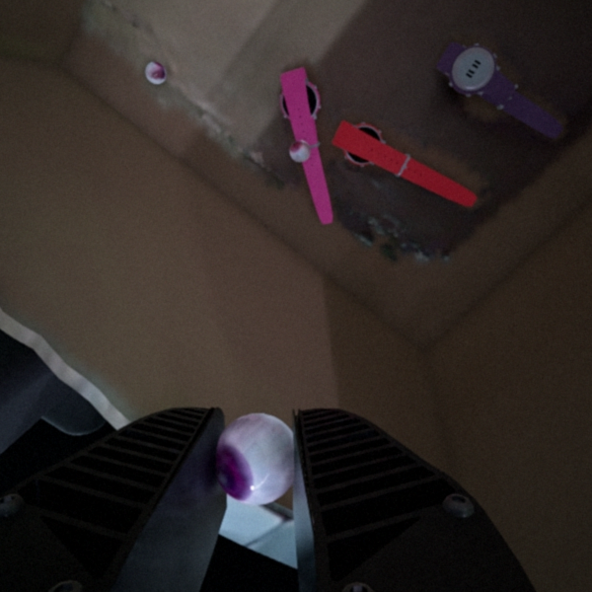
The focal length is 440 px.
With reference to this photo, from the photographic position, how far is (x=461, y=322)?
1.492 feet

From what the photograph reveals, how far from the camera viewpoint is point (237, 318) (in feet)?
0.954

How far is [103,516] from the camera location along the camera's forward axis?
0.203ft

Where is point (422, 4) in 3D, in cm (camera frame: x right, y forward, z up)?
(10.6, 37.4, 24.5)

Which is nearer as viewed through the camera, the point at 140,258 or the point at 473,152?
the point at 140,258

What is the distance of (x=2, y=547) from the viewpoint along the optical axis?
5.2 centimetres

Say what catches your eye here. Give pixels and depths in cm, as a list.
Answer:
- red strap (351, 140): 39.1 cm
- toy eye (251, 479): 8.7 cm
- pink strip (295, 83): 38.6 cm

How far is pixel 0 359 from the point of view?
40.3cm

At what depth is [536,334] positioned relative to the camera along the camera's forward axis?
334 millimetres

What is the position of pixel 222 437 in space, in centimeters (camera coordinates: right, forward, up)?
(-1.5, 9.3, -3.0)

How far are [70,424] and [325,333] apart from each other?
562 mm

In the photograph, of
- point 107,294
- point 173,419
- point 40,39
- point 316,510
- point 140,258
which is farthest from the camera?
point 40,39

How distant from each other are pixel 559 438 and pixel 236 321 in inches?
7.89

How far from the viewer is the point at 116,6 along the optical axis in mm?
411

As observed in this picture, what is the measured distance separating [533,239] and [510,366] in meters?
0.154

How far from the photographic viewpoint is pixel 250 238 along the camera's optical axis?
41.0cm

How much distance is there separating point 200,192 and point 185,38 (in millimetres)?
141

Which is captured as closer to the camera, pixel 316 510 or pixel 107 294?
pixel 316 510
